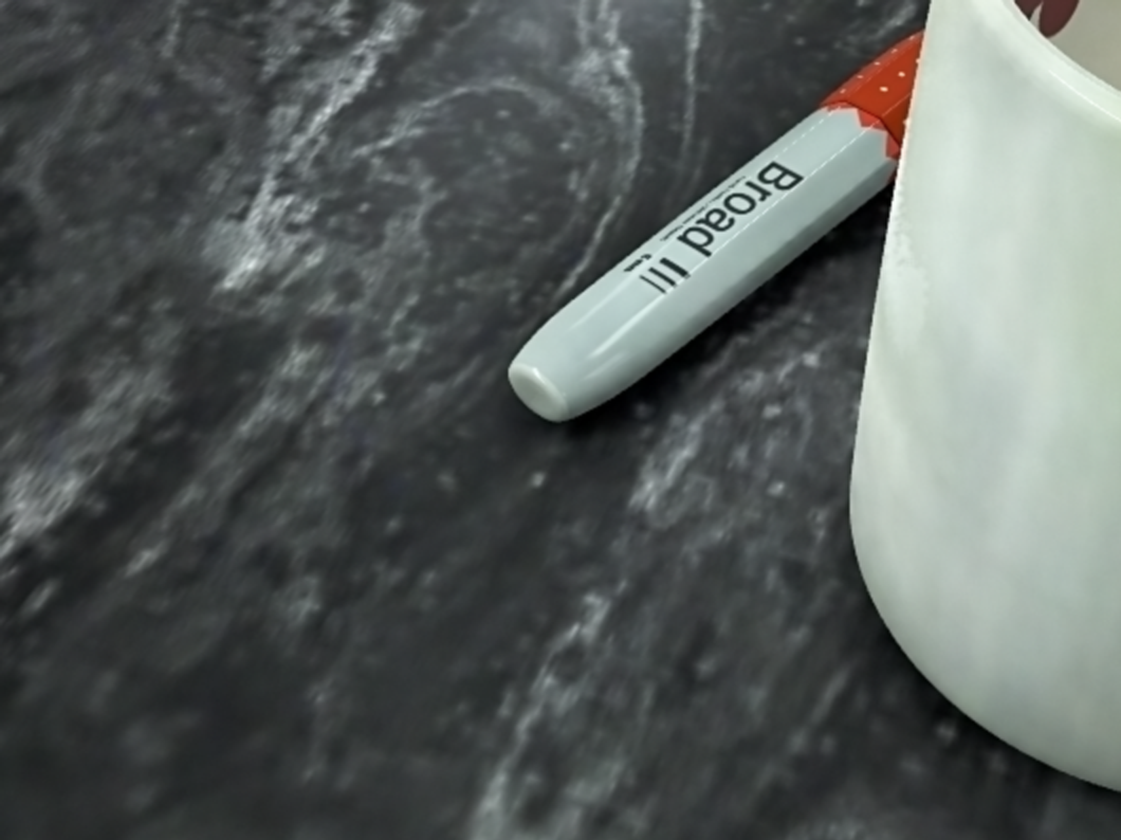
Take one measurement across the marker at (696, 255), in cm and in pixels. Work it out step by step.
True span ≈ 1.9 cm
Opposite edges: (671, 223), (735, 305)
Apparent span = √((735 − 671)² + (305 − 223)²) = 104 px
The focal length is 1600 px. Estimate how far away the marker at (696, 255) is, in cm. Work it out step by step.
Depth = focal length × true span ÷ apparent span = 1600 × 1.9 ÷ 104 = 29.2 cm
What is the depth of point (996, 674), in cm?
21.4
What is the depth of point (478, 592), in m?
0.247
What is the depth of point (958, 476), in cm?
19.9
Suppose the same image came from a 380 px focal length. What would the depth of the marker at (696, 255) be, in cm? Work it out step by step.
Depth = focal length × true span ÷ apparent span = 380 × 1.9 ÷ 104 = 6.9 cm
